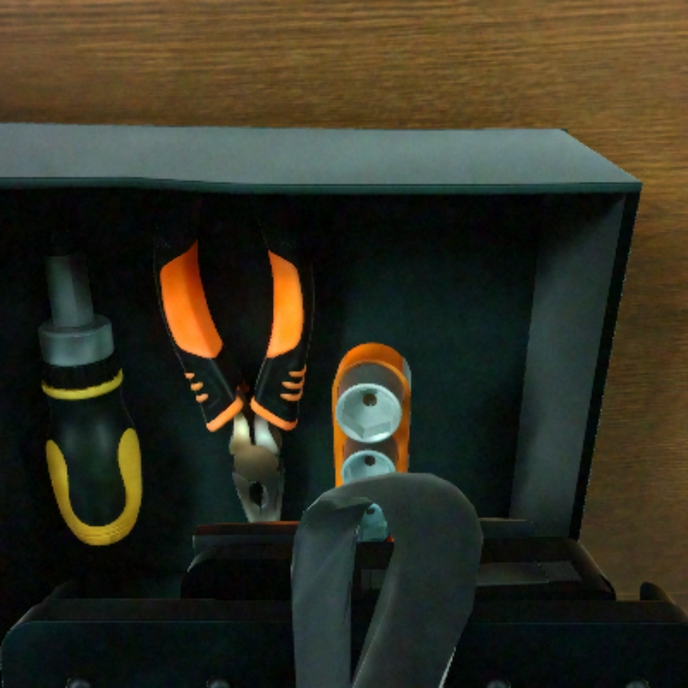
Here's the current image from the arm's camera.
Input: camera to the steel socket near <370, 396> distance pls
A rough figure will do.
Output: around 19 cm
